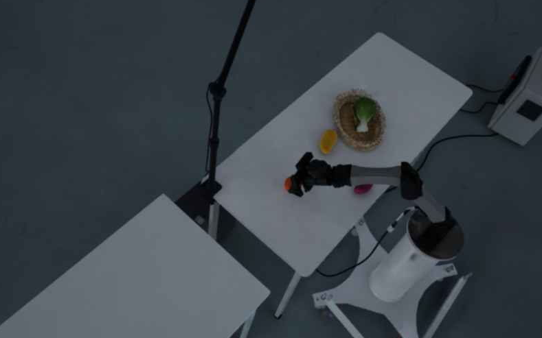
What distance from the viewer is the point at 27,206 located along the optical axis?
274.1 centimetres

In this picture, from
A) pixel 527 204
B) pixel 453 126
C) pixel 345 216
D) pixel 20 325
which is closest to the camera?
pixel 20 325

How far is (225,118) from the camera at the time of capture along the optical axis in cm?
326.4

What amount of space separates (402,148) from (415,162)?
3.183 feet

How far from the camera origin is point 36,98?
314.5 cm

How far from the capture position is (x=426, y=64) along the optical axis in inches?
106.01

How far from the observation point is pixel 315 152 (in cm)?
228.2

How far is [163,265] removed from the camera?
1.897 meters

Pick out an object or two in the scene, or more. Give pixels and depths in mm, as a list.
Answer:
- control box [527, 115]: 3246 mm
- green bok choy [360, 109]: 2364 mm
- brown wicker basket [351, 138]: 2267 mm

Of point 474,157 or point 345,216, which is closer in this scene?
point 345,216

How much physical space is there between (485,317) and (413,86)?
130.7 cm

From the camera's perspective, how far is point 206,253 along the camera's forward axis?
194.9cm

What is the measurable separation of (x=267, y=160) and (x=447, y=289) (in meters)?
1.359

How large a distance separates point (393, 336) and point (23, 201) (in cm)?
214.9

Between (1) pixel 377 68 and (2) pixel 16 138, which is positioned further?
(2) pixel 16 138

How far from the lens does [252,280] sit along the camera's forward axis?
1916 millimetres

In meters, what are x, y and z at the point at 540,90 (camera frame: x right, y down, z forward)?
(1.651, -0.482, 3.141)

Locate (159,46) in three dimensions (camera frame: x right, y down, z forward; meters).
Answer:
(-0.800, -0.880, 3.530)
